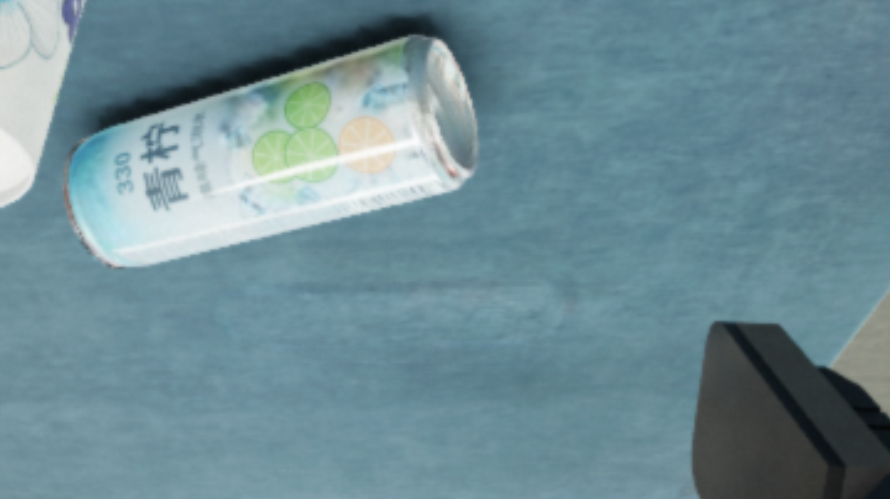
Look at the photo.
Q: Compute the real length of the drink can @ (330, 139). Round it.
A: 15cm.
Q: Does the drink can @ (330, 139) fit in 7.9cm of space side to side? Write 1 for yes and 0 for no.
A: 1
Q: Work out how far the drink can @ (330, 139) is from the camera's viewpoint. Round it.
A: The camera is 42cm from the drink can @ (330, 139).
